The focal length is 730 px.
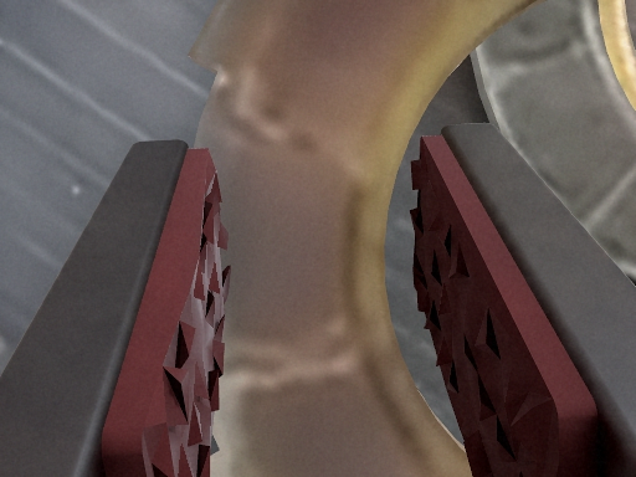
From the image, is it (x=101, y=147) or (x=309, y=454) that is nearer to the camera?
(x=309, y=454)

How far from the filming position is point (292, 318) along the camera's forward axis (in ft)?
0.241

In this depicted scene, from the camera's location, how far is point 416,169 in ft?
0.225

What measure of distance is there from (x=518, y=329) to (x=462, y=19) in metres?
0.041

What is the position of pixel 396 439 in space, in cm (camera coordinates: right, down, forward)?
(0.8, 2.0, 7.4)

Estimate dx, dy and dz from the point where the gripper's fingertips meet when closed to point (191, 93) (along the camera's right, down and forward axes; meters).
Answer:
(-0.021, -0.021, 0.045)

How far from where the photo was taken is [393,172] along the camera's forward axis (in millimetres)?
73

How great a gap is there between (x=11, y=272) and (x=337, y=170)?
6.9 cm

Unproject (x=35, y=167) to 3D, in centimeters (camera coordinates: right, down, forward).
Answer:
(-4.6, -1.2, 11.8)

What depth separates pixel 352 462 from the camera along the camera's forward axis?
74mm

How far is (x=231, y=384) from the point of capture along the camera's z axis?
74 millimetres

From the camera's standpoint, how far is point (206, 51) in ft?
0.239

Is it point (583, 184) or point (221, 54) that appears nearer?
point (221, 54)

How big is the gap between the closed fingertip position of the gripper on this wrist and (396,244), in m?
0.048

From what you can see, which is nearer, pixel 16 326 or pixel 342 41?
pixel 342 41

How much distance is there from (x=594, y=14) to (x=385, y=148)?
5.9 cm

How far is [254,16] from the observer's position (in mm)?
73

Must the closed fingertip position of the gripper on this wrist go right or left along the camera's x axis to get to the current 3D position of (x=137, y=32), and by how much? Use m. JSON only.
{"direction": "left", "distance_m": 0.030}

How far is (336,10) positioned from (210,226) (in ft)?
0.089

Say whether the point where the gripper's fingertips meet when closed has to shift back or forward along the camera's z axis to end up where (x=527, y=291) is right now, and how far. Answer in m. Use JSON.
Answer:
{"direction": "back", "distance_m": 0.029}

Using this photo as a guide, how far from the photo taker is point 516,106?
11.1 cm

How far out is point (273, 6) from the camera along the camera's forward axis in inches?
2.86

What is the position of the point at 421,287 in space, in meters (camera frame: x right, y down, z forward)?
(0.010, 0.005, 0.070)

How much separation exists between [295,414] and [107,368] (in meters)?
0.038
